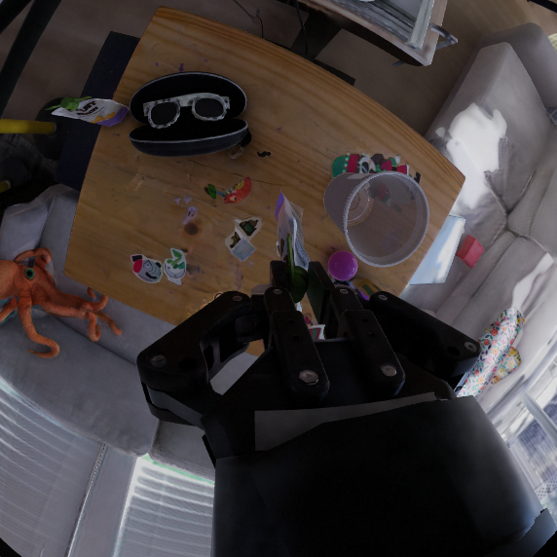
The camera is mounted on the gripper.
Seen from the camera, of the plastic cup located at 398,193 and the purple ball located at 343,268 the further one is the purple ball.
The camera is separated from point 76,174 by 800 millimetres.
The distance from the camera to the drink pouch located at 105,115 comes out to 292 millimetres.
Along the viewing axis, point 41,292 lies beyond point 282,305 by 675 millimetres.
Of point 279,273 and point 316,215, the one farther from the camera is point 316,215.
Point 241,135 sits 331 millimetres from the camera.
The camera is separated from point 13,183 by 1016 millimetres.
